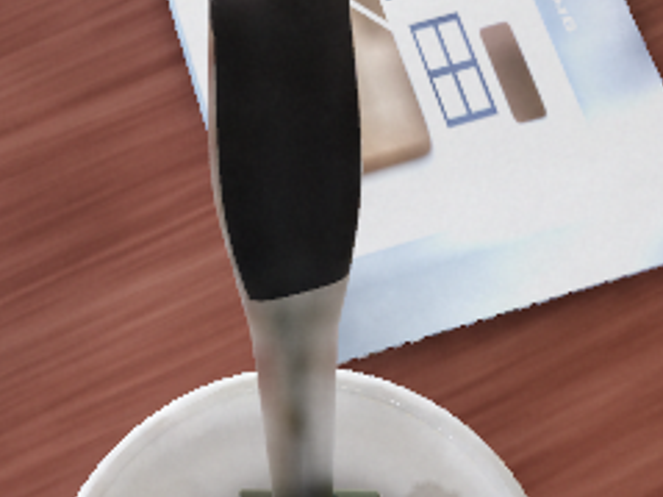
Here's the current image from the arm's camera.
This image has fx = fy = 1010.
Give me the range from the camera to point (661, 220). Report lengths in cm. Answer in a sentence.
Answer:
From the viewpoint of this photo, point (661, 220) is 28.0 cm away.
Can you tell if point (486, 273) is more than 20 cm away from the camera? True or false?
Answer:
true
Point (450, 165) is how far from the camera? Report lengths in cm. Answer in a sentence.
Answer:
Point (450, 165) is at a depth of 28.5 cm.
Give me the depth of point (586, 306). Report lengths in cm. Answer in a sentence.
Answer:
From where the picture was taken, point (586, 306) is about 27.5 cm away.
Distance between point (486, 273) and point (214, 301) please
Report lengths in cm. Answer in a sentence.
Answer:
Point (214, 301) lies at a distance from point (486, 273) of about 7.4 cm.
